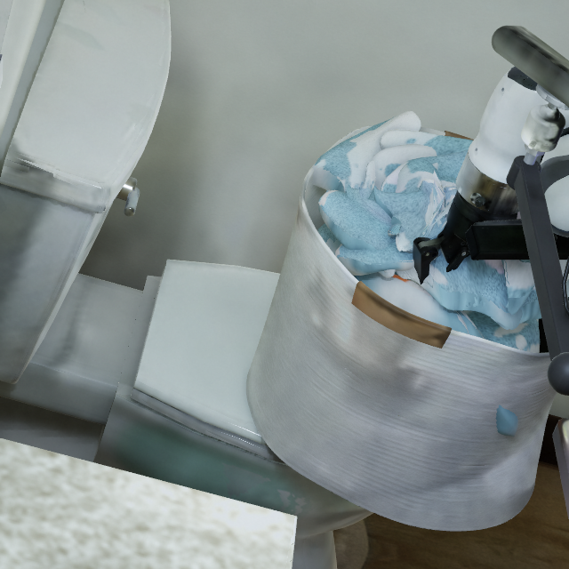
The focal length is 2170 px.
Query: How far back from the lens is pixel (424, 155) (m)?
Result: About 2.81m.
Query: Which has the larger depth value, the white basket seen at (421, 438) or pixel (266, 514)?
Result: the white basket seen at (421, 438)
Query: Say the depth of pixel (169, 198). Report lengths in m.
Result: The camera is 3.45m from pixel (169, 198).
